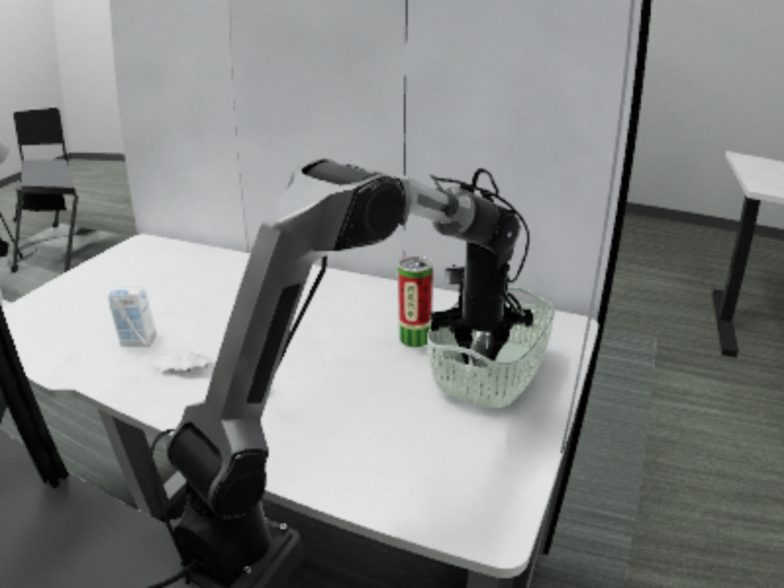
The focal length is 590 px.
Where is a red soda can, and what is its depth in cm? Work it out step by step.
Position in the image: (408, 324)
Edges: (415, 257), (415, 348)
Size in the image = 348 - 257 = 91 px
Physical size ≈ 15.1 cm
Distance = focal length · physical size / size in the image = 590 · 15.1 / 91 = 97.9 cm
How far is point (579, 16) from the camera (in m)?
0.853
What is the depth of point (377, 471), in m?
0.722
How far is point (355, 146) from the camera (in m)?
1.104
